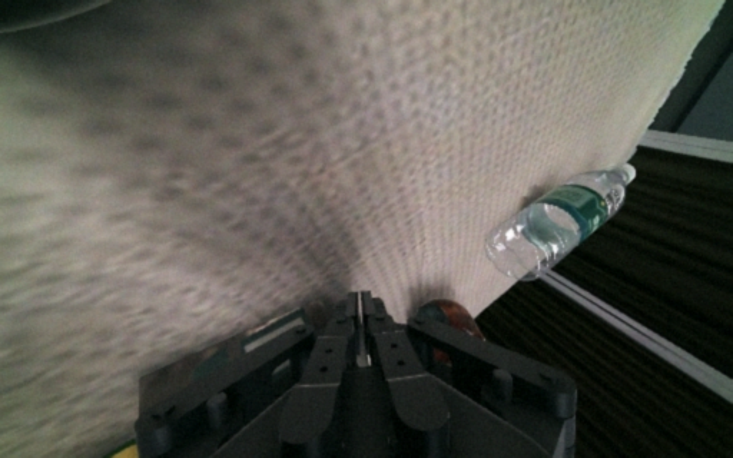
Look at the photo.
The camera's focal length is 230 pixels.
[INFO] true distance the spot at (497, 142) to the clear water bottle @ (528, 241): 3.9 inches.
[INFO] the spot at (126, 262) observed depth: 3.6 inches.
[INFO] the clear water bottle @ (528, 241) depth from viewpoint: 8.3 inches.
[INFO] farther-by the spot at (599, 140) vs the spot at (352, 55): 7.8 inches.
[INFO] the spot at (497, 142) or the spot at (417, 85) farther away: The spot at (497, 142).
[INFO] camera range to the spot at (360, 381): 2.8 inches.
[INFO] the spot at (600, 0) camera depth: 6.2 inches.
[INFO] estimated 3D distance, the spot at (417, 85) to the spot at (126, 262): 6.1 inches.
